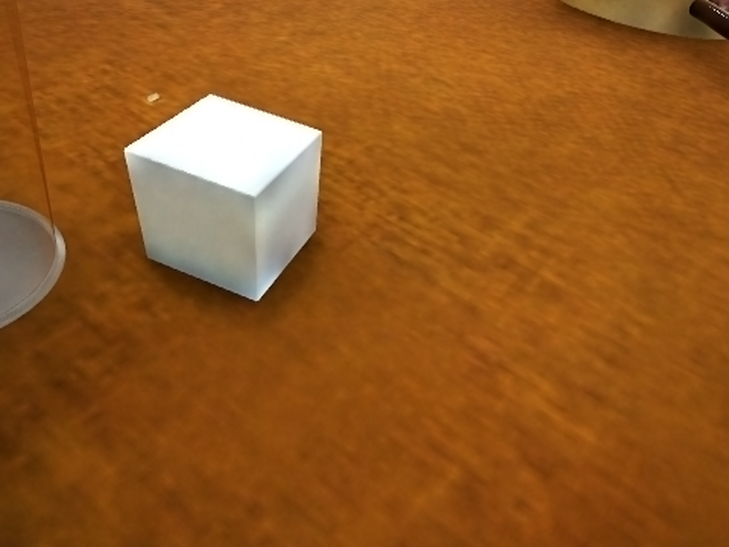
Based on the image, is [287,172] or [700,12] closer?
[287,172]

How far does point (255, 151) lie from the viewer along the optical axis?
0.09 m

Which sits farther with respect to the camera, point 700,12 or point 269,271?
point 700,12

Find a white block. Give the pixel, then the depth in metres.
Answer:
(225, 233), 0.092 metres

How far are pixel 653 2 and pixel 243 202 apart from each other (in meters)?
0.21

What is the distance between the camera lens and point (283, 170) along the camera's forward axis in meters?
0.09

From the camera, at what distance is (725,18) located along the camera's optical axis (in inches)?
7.68

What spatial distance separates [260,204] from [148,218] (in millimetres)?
24

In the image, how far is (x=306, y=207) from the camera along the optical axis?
107 millimetres

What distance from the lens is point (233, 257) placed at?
3.77 inches

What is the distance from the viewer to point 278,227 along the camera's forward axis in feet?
0.32

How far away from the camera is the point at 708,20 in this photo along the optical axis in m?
0.20

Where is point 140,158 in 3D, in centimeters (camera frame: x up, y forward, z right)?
(1.9, 8.9, -3.7)

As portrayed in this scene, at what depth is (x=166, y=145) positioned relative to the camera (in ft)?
0.30

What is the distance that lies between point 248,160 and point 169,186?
0.01 m

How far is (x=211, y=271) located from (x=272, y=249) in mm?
12

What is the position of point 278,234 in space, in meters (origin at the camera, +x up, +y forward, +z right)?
(0.007, 0.099, -0.016)
